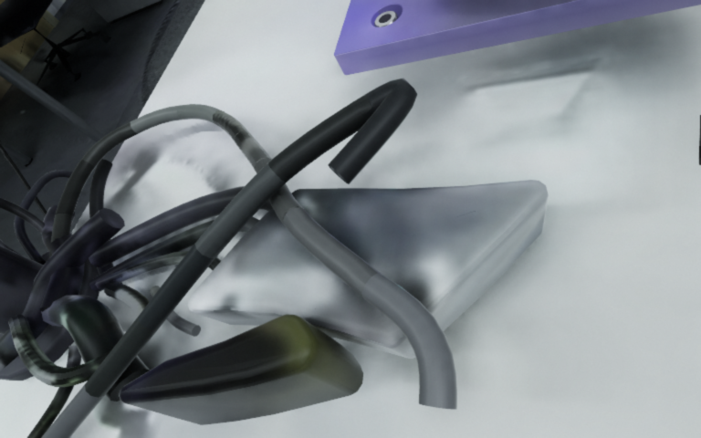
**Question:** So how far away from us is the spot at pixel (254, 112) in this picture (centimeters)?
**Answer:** Around 23.1 centimeters

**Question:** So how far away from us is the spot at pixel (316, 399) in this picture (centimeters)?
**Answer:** Around 12.5 centimeters

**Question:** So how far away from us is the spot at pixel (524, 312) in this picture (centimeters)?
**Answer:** Around 11.9 centimeters

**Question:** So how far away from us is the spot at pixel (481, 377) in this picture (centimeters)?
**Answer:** Around 11.5 centimeters

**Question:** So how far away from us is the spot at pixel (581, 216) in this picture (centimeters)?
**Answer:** Around 12.6 centimeters

